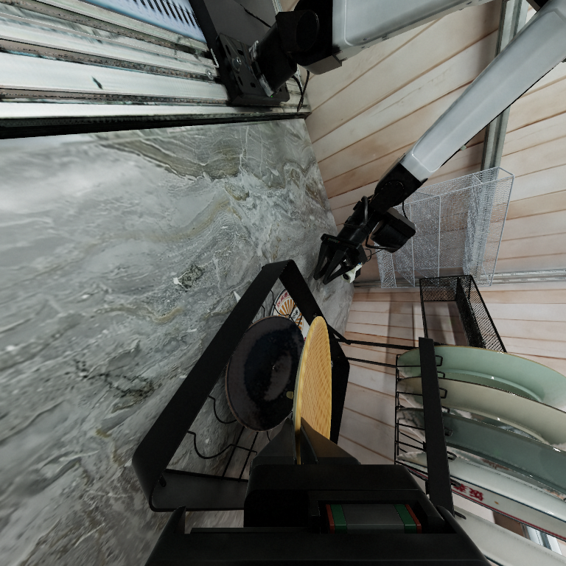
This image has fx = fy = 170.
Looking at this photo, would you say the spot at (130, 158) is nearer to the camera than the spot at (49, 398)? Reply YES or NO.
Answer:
NO.
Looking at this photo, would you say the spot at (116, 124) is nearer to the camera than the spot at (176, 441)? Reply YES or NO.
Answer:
NO.
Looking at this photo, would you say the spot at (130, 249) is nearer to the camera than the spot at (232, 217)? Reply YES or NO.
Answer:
YES.
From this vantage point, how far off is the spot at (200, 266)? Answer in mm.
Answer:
237 mm.
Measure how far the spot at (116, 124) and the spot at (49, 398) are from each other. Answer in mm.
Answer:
278 mm.
